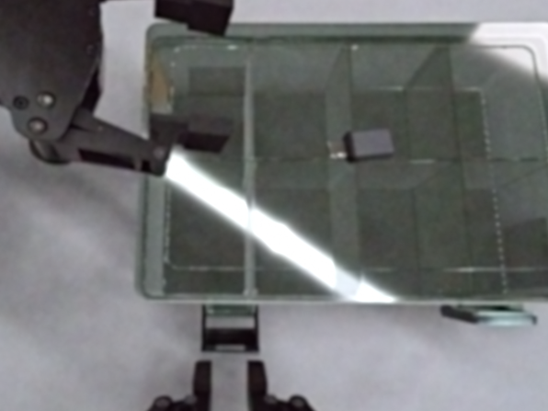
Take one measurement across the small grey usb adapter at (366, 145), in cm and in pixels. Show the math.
True span ~ 2.6 cm
Edge pixels: (328, 150), (391, 142)
Apparent span = sqrt((391 - 328)**2 + (150 - 142)**2) = 64 px
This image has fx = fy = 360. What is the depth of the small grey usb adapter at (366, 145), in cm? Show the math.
Distance = focal length * true span / apparent span = 360 * 2.6 / 64 = 14.6 cm
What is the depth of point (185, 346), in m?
0.196
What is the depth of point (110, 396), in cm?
19.2
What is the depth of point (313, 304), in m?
0.199
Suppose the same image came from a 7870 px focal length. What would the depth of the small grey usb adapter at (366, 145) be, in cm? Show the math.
Distance = focal length * true span / apparent span = 7870 * 2.6 / 64 = 319.7 cm
